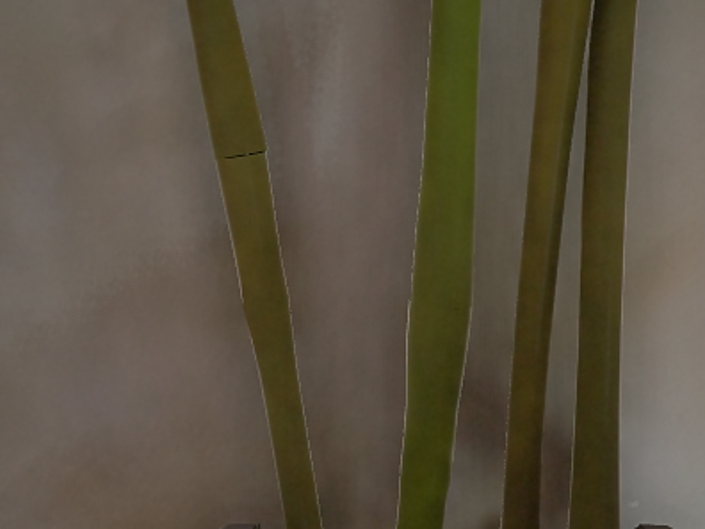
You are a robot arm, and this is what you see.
What's the distance from my viewpoint to point [579, 504]?
About 3.0 in
How far back from the lens is point [205, 157]?
About 4.0 in
Which one is closer up, point [442, 271] or point [150, 236]?
Point [442, 271]
What's the depth of point [520, 522] in this frame?
About 3.3 in
